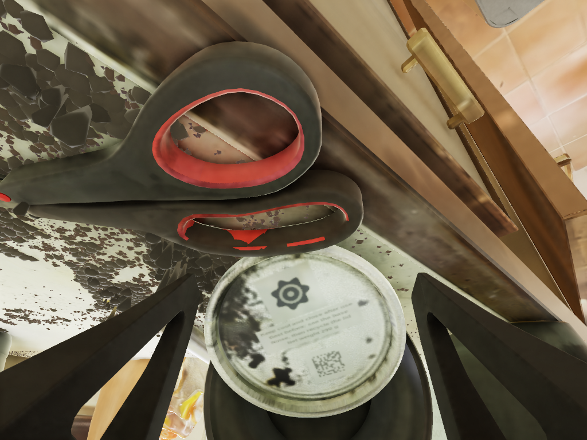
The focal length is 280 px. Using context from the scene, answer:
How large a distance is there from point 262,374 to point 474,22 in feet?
3.60

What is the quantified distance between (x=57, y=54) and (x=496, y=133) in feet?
1.24

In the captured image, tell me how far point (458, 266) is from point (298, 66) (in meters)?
0.12

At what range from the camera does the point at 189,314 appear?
0.11 m

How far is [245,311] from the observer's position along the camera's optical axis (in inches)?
5.13

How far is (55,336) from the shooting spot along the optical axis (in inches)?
10.99

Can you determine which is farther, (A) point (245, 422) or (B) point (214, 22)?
(A) point (245, 422)

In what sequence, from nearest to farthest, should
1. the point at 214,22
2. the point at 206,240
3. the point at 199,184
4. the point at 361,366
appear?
the point at 214,22
the point at 199,184
the point at 206,240
the point at 361,366

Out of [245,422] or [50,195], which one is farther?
[245,422]

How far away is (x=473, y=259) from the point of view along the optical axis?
0.13m

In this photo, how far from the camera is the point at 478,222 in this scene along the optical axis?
148 mm

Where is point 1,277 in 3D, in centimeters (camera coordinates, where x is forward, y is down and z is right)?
(17.0, 3.5, -17.9)

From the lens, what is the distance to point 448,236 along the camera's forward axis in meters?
0.12

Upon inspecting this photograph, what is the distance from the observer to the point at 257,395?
0.458 feet

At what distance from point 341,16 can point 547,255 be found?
1.492ft

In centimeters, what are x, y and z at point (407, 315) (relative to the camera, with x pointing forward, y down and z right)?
(19.2, 6.6, 7.8)

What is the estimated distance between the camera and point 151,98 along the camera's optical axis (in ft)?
0.21

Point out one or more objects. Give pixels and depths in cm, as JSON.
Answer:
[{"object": "white round lid", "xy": [327, 321], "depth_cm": 12.9}]
